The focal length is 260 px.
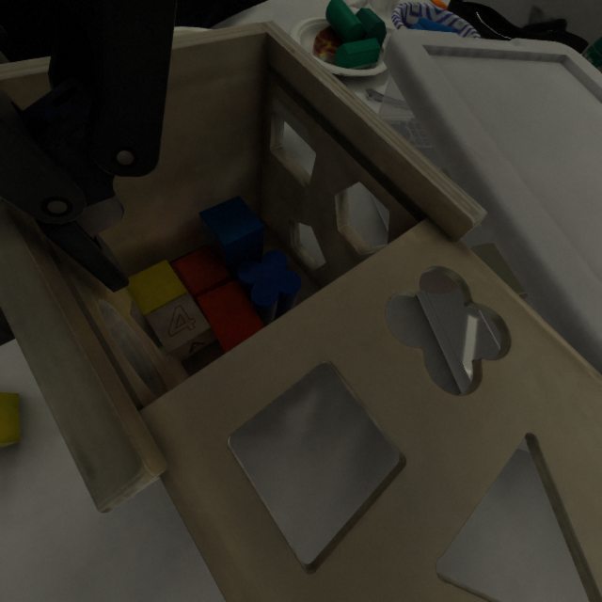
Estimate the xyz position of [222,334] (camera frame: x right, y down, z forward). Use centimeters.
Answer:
(-4.9, 2.1, 16.3)

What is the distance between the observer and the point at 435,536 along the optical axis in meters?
0.07

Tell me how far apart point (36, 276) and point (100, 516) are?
6.72 inches

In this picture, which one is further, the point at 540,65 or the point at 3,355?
the point at 540,65

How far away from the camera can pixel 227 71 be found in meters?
0.13

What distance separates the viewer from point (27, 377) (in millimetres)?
175

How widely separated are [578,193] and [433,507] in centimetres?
20.2

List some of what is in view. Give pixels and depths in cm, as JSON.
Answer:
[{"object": "yellow cube", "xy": [164, 286], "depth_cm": 16.9}, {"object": "blue clover block", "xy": [266, 277], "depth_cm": 17.2}, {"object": "numbered cube", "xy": [183, 330], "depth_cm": 16.1}]

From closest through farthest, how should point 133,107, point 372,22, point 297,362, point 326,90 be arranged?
1. point 133,107
2. point 297,362
3. point 326,90
4. point 372,22

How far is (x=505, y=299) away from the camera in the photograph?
0.10 meters

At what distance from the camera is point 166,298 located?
0.546 feet

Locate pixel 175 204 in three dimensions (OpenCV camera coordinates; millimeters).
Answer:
(-81, -62, 168)

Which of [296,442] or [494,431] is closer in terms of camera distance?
[494,431]

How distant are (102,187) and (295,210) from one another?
13.2 cm

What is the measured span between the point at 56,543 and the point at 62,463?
0.131 feet

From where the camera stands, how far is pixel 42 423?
166mm

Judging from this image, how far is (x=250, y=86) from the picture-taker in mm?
138

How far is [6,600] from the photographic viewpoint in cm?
13.5
